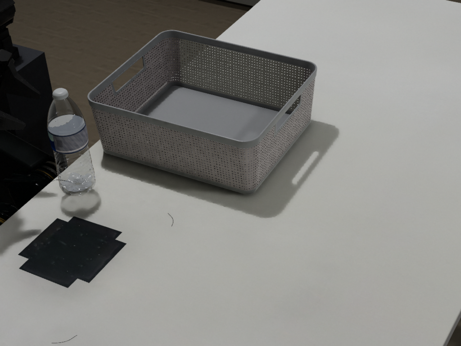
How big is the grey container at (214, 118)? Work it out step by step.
True size ≈ 39.4 cm
Edge pixels: (96, 85), (301, 133)
Apparent size = √((301 − 96)² + (133 − 85)²) = 211 px
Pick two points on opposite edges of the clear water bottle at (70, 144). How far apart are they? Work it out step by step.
True size ≈ 6.3 cm
Edge pixels: (52, 148), (88, 141)
Apparent size = √((88 − 52)² + (148 − 141)²) = 37 px
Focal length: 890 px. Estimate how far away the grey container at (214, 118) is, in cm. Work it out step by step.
Depth = focal length × true size / apparent size = 890 × 39.4 / 211 = 166.2 cm
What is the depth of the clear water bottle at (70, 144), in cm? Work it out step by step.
Depth = focal length × true size / apparent size = 890 × 6.3 / 37 = 151.5 cm
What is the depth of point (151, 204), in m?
1.557
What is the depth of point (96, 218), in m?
1.534
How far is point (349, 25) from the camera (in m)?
2.035
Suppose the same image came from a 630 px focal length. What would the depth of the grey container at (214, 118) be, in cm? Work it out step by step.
Depth = focal length × true size / apparent size = 630 × 39.4 / 211 = 117.6 cm
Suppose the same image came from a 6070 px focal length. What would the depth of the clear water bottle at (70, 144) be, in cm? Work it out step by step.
Depth = focal length × true size / apparent size = 6070 × 6.3 / 37 = 1033.5 cm
